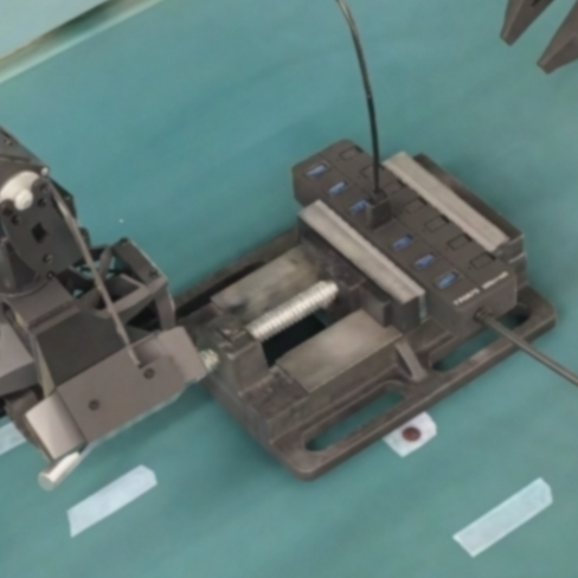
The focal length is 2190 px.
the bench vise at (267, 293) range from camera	129 cm.
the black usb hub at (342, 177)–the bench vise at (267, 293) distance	9 cm.
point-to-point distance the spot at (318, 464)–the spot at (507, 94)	34 cm.
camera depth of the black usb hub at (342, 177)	132 cm.
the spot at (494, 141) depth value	141 cm.
